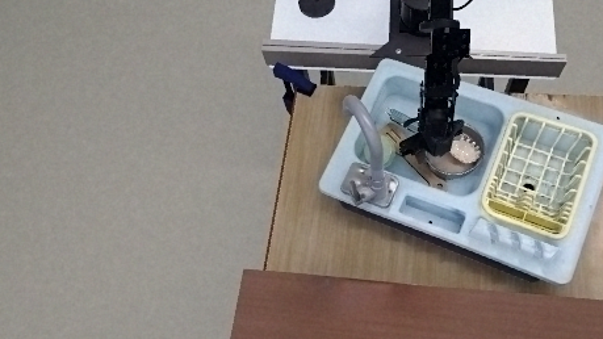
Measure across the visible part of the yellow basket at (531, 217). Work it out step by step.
Real size: about 13.4 cm
Opposite edges: (494, 160), (583, 190)
Size in the image = sqrt((583 - 494)^2 + (190 - 160)^2) = 94 px
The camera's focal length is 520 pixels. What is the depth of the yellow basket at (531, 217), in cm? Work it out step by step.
Depth = focal length * real size / size in the image = 520 * 13.4 / 94 = 74.1 cm
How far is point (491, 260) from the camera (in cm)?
78.2
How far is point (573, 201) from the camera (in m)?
0.762
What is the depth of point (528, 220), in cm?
79.4
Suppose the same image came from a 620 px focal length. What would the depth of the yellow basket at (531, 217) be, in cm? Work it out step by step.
Depth = focal length * real size / size in the image = 620 * 13.4 / 94 = 88.4 cm
